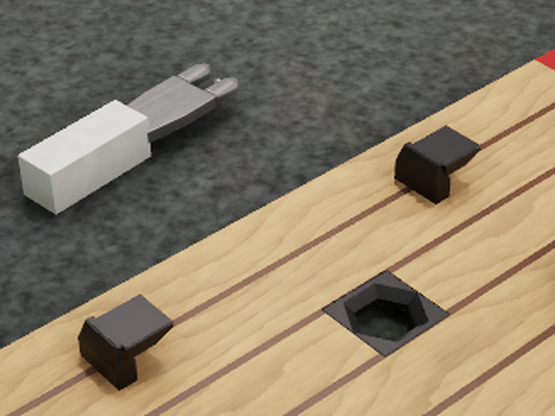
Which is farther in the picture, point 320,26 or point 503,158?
point 320,26

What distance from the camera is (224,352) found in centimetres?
23.6

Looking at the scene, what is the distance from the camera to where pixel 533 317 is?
0.793 feet

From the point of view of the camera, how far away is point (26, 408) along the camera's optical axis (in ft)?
0.743

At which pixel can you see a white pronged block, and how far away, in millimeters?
(87, 149), 274 millimeters

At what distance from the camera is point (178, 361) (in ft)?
0.769

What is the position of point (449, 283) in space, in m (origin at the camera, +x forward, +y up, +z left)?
(0.249, -0.013, -0.031)

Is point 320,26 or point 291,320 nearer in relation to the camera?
point 291,320

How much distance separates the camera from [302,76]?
1.025ft

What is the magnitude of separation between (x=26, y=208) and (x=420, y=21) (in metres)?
0.110

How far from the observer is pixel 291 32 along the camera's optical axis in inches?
12.89

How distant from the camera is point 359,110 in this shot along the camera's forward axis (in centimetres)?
30.2

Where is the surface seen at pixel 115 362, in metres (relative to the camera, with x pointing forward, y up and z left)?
(0.226, -0.025, 0.026)

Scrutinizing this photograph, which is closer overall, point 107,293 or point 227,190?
point 107,293

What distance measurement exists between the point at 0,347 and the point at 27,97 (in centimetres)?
7.9

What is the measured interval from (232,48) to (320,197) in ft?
0.218

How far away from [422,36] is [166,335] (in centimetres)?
11.9

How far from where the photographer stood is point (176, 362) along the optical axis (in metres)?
0.234
